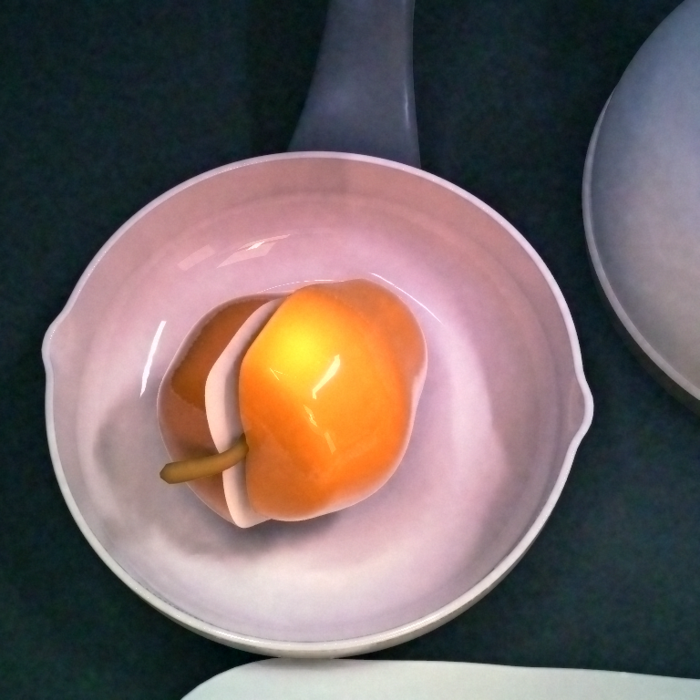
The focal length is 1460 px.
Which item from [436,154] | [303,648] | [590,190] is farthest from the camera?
[436,154]

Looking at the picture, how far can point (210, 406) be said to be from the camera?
0.983 feet

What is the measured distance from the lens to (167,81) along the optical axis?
0.388 m

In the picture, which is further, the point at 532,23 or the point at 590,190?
the point at 532,23

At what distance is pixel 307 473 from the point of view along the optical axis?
299 mm

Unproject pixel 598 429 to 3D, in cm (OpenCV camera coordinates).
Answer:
(5.9, 1.9, 34.3)

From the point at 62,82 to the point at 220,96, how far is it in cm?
4.3

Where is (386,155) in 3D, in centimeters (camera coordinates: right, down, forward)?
(0.9, -4.6, 34.7)

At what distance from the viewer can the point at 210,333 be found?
30.4 cm

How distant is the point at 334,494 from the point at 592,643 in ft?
0.231

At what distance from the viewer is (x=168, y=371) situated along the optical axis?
308 millimetres

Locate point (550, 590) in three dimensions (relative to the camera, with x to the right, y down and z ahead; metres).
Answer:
(0.045, 0.054, 0.329)

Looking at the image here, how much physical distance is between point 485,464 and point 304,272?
6.6cm

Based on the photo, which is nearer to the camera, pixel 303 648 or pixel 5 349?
pixel 303 648

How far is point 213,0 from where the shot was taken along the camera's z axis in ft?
1.304

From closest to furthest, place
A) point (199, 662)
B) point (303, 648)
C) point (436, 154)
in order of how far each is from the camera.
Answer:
point (303, 648) → point (199, 662) → point (436, 154)

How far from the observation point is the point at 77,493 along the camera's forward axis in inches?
12.44

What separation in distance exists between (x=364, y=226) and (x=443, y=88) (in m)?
0.051

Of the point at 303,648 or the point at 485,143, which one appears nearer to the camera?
the point at 303,648

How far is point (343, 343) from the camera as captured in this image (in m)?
0.298

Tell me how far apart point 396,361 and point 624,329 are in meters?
0.066

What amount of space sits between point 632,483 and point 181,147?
0.473 feet

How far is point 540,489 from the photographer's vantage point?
0.322m
